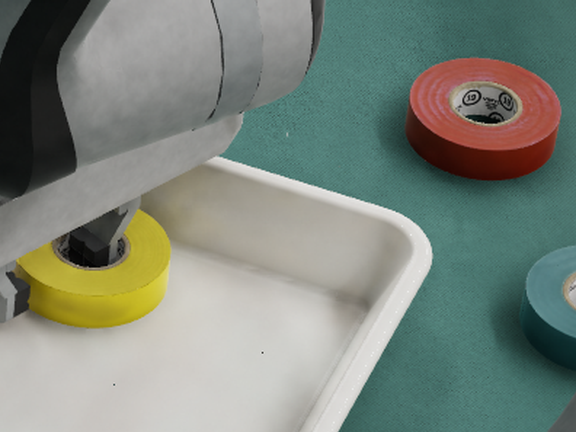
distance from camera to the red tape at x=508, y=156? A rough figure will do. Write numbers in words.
one hundred eighty centimetres

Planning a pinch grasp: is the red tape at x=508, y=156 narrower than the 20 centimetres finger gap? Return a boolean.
true

